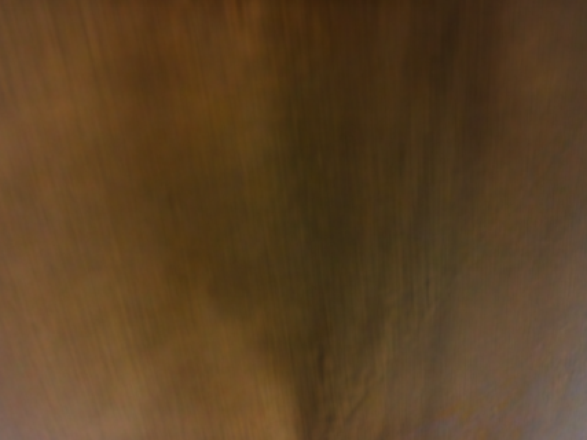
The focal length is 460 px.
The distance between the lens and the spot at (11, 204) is 99 mm.
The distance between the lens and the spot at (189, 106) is 108 mm.
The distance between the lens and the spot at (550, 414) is 204 mm.
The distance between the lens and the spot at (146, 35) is 100 mm.
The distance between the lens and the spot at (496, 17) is 135 mm.
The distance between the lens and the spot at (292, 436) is 149 mm.
